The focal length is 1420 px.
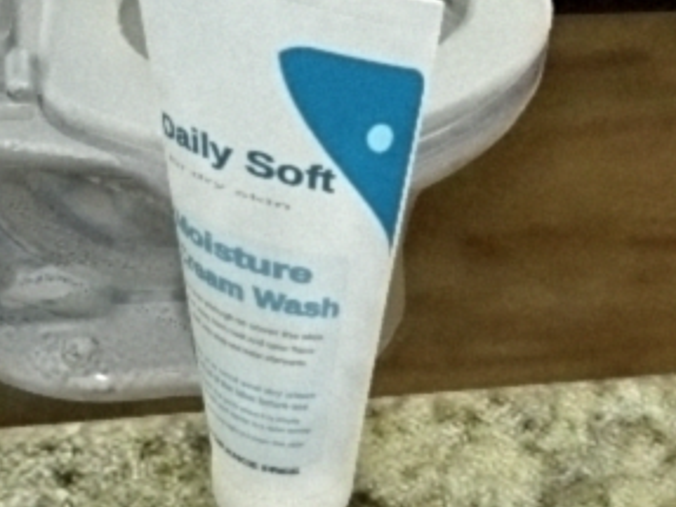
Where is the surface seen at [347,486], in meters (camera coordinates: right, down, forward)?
(0.003, 0.067, 0.405)

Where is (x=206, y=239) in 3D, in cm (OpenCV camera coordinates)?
(-3.0, -0.3, 32.2)

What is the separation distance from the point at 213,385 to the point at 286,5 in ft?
0.405

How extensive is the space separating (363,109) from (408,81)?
0.012 m

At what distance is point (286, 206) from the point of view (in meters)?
0.305

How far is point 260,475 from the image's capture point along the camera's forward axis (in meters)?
0.380

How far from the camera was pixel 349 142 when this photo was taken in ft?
0.950

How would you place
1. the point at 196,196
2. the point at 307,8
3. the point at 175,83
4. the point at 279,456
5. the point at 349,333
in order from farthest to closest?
the point at 279,456, the point at 349,333, the point at 196,196, the point at 175,83, the point at 307,8

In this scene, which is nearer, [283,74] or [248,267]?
[283,74]

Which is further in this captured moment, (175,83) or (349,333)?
(349,333)

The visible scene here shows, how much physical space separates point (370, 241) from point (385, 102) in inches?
1.59

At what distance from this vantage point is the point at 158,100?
0.301 m

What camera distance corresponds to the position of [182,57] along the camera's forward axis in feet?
0.942

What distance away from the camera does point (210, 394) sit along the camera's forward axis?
367 millimetres

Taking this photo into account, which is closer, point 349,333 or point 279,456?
point 349,333

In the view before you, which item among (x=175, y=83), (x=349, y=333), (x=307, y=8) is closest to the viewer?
(x=307, y=8)

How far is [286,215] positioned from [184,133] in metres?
0.028

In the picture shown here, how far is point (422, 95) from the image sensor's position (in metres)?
0.279

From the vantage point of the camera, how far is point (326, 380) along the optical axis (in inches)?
13.68

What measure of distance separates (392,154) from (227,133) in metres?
0.035

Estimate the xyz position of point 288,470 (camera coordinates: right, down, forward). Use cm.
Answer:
(-1.3, 5.8, 37.7)

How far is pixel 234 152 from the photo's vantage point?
0.299 metres

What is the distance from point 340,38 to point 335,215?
0.046m
